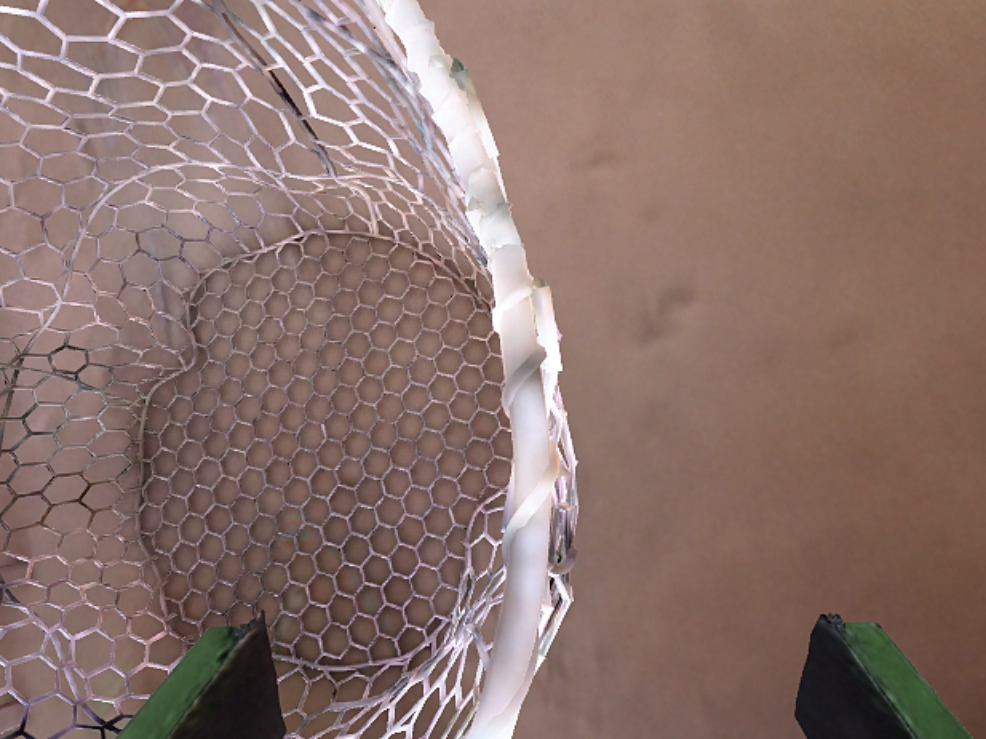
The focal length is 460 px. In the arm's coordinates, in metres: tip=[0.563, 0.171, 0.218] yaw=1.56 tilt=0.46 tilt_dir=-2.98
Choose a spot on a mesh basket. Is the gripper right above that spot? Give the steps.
Mesh basket: at (516, 303)
Spot straight below the gripper: (566, 505)
Offset right in the image ~ -0.006 m
Offset up in the image ~ 0.060 m
Image right, in the arm's axes = (cos(yaw), sin(yaw)) = (cos(1.56), sin(1.56)) = (0.011, 1.000)
Image up, in the arm's axes = (-sin(yaw), cos(yaw)) = (-1.000, 0.011)
Move = offset right * image right + offset up * image up = -0.006 * (0.011, 1.000) + 0.060 * (-1.000, 0.011) = (-0.060, -0.005) m
Goal = tip + move = (0.563, 0.171) + (-0.060, -0.005) = (0.503, 0.166) m
Distance to move = sqrt((-0.060)**2 + (-0.005)**2) = 0.060 m
Lined up (within 0.02 m)? 0.060 >= 0.02, so no
